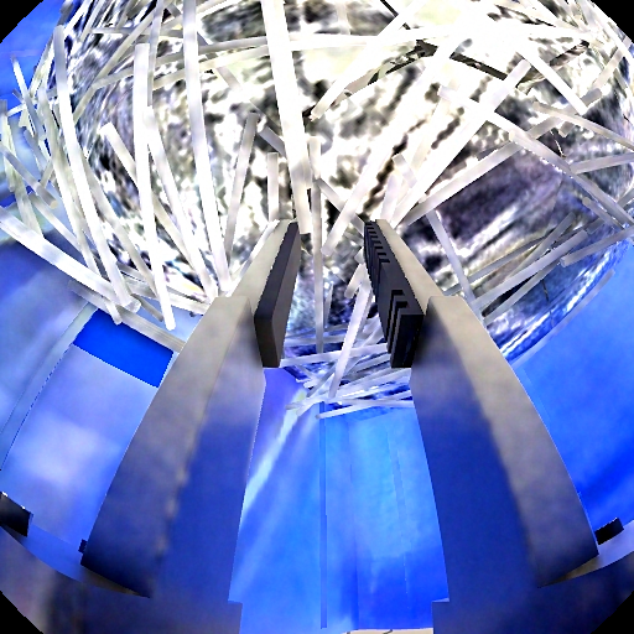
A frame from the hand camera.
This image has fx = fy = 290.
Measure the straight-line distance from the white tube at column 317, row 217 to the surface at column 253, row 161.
Around 3.5 centimeters, point to point.
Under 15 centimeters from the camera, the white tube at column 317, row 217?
yep
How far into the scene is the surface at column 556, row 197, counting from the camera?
Approximately 9.8 centimeters.
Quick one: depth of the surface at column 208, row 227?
Estimated at 8.5 centimeters.
